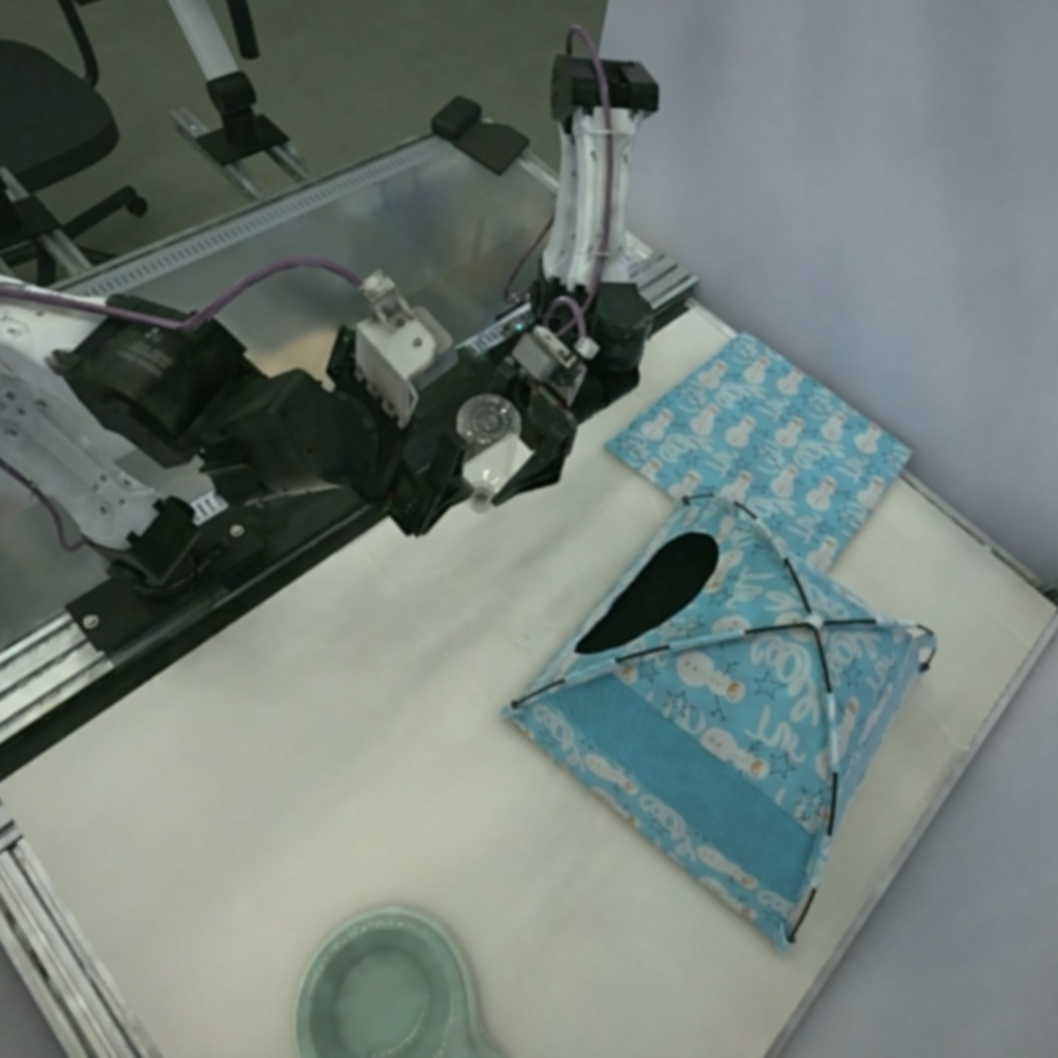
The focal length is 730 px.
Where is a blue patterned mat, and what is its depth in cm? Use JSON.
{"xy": [772, 412], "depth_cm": 112.6}
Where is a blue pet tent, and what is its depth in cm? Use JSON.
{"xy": [758, 691], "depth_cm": 66.3}
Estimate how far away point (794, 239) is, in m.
1.085
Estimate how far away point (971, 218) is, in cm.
89.2
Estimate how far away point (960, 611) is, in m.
1.009
